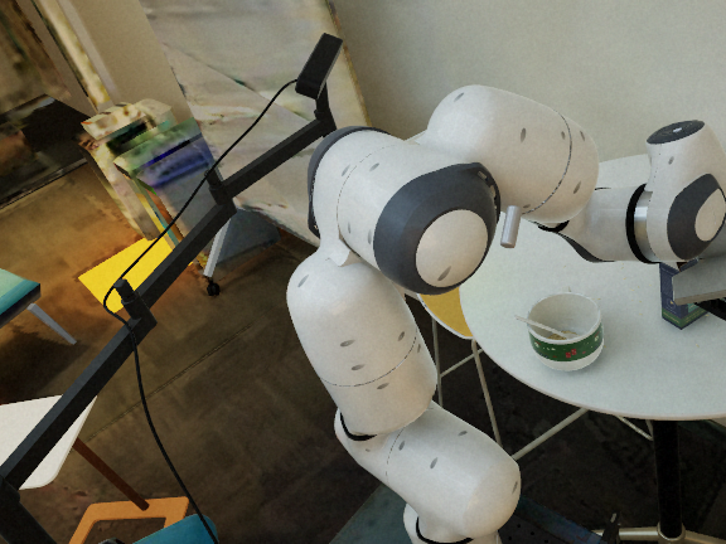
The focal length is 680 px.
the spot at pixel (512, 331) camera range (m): 1.2
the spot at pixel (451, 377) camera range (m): 2.6
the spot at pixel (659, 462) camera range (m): 1.6
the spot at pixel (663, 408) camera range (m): 1.0
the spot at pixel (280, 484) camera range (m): 2.5
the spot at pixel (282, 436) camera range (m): 2.6
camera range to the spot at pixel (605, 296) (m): 1.2
